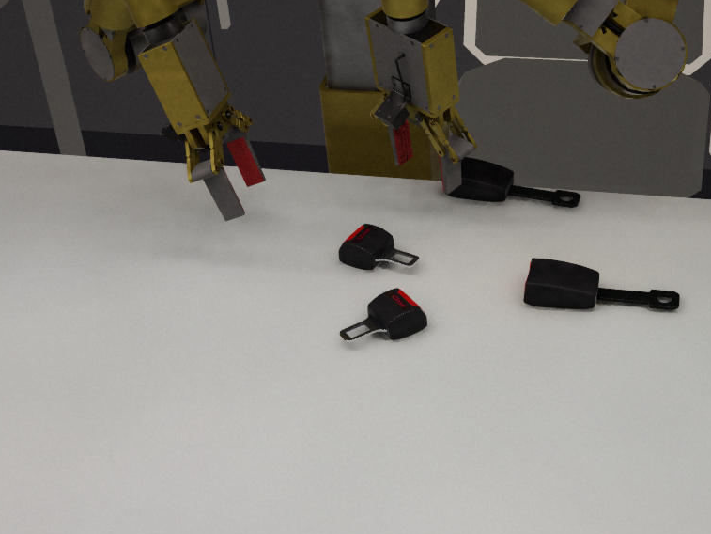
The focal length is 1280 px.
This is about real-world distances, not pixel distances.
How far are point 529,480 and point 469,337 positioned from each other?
0.211m

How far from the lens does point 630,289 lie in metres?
1.354

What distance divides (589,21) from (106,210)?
643 mm

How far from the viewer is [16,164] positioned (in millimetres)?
1685

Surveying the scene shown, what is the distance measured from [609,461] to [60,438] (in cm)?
52.1

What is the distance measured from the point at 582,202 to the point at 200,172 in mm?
459

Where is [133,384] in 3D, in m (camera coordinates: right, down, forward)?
(-0.224, 0.119, 1.294)

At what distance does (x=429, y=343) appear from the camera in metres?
1.308

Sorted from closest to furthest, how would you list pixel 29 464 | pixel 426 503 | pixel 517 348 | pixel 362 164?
pixel 426 503 < pixel 29 464 < pixel 517 348 < pixel 362 164

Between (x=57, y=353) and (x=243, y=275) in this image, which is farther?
(x=243, y=275)

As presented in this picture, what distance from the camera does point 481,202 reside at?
4.969 ft

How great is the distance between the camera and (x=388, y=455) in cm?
118.0

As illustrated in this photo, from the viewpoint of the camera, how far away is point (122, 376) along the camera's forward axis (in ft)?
4.286

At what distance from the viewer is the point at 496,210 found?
149.9cm

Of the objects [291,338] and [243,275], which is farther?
[243,275]

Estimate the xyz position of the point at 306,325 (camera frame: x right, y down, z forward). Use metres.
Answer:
(-0.052, 0.062, 1.349)

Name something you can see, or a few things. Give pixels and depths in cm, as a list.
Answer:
- black seat belt extender [358, 253]: 141.1 cm
- black seat belt buckle [484, 183]: 149.7 cm

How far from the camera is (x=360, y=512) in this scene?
3.689 feet
